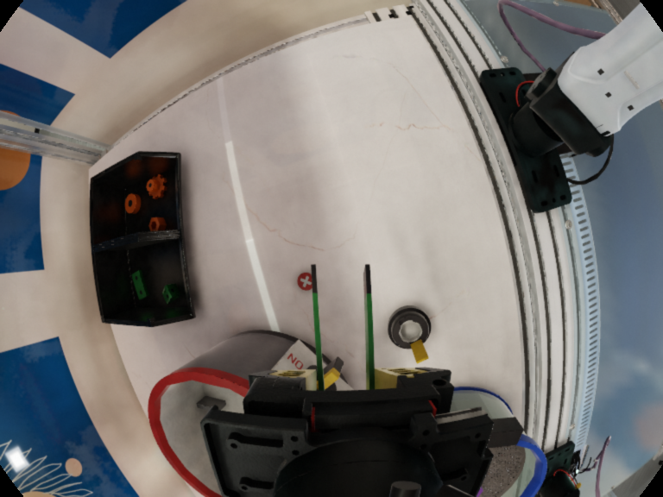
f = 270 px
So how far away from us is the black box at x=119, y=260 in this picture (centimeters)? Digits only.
37
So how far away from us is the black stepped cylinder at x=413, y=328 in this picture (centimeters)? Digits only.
30
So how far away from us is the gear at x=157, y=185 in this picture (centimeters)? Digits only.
36
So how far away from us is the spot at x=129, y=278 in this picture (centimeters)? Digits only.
39
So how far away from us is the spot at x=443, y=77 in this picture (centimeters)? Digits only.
30
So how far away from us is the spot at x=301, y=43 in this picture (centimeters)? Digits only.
33
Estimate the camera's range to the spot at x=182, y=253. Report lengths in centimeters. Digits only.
34
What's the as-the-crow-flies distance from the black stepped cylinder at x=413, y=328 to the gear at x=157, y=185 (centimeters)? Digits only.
42
